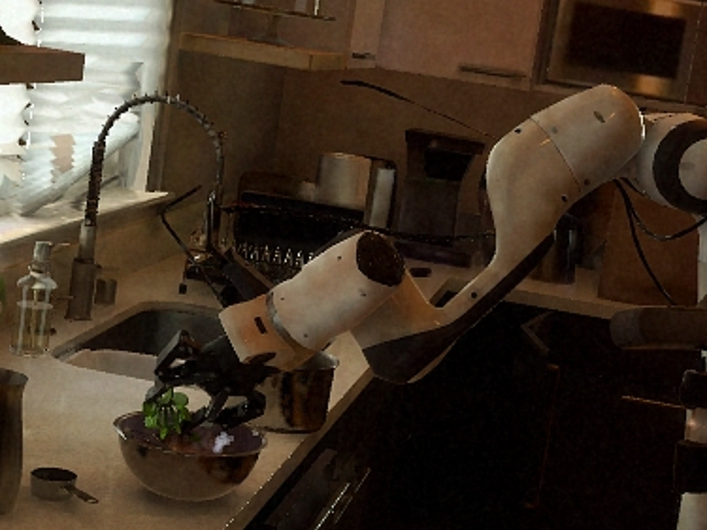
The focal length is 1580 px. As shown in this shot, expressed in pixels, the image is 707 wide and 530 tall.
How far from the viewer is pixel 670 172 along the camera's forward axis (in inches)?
69.12

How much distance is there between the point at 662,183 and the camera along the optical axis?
69.68 inches

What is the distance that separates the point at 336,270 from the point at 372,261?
0.040m

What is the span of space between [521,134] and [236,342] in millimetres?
403

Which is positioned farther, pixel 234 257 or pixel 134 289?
pixel 134 289

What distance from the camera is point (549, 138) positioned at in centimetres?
178.6

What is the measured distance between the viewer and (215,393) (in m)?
1.839

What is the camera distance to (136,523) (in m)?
1.877

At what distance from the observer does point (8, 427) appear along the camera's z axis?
5.943ft

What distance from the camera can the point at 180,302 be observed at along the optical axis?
3.245 m

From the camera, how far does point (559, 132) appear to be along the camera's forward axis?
1.786m

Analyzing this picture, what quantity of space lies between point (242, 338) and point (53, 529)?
13.16 inches

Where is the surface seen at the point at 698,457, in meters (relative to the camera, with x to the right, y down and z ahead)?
(0.278, 0.155, 1.276)

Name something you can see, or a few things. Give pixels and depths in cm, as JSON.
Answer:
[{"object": "glass soap dispenser", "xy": [42, 304], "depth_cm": 257.1}]

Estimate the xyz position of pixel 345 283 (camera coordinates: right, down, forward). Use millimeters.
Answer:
(-8, 20, 1698)

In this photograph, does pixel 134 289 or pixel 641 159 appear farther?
pixel 134 289

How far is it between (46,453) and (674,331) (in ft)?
3.593
